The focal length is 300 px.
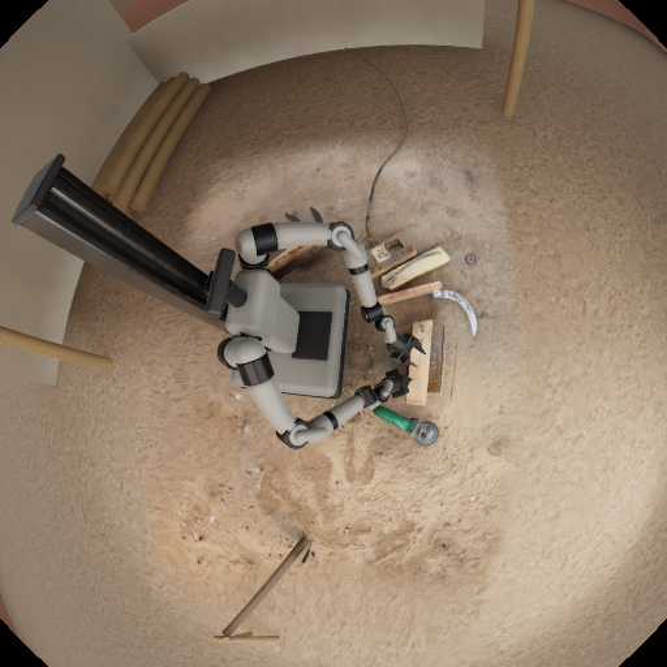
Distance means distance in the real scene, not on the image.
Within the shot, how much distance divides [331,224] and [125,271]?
0.57 m

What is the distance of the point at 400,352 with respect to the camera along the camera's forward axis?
101.6 cm

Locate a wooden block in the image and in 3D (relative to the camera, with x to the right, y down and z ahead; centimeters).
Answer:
(439, 356), at (43.3, 9.3, 117.9)

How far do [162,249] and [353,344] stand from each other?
937 millimetres

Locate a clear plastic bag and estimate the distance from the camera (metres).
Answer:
(351, 211), 1.534 metres

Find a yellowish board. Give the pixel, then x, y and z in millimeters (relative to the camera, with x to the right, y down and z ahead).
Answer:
(411,270), at (363, -296, 1364)

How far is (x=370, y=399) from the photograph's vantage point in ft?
3.15

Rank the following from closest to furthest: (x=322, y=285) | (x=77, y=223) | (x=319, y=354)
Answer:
(x=77, y=223) < (x=319, y=354) < (x=322, y=285)

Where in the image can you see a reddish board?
(384,300)

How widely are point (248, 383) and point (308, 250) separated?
91.7cm

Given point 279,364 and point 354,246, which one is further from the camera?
point 279,364

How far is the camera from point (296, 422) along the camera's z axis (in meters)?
0.80

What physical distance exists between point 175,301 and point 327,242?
1.517ft

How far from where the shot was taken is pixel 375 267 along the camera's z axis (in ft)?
4.55

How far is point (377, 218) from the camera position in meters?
1.50

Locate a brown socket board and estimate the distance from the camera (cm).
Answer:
(396,255), 137.9 cm

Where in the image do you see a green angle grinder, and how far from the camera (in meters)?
(427, 435), 1.125 meters

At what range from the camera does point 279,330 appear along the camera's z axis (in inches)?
40.01

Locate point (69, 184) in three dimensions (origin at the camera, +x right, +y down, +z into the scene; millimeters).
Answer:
(-461, -261, 338)

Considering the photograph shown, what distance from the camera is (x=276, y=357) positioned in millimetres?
1223

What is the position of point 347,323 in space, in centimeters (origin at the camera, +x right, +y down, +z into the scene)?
(5.9, -4.2, 130.1)

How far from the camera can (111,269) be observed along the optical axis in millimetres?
524

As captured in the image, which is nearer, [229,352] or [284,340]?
[229,352]
